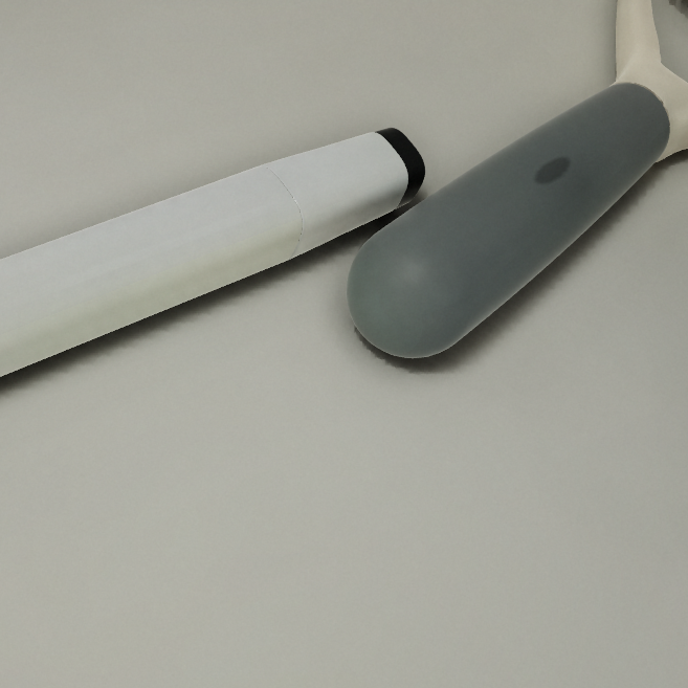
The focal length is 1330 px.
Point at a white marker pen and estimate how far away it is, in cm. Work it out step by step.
Position in the image: (251, 209)
Edge pixels: (39, 245), (78, 345)
Span in the image = sqrt((78 - 39)**2 + (345 - 245)**2) = 107 px
Real span ~ 1.7 cm
Distance = focal length * real span / span in the image = 1330 * 1.7 / 107 = 21.1 cm
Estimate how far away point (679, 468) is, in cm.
23.7
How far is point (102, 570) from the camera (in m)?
0.203
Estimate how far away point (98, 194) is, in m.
0.239
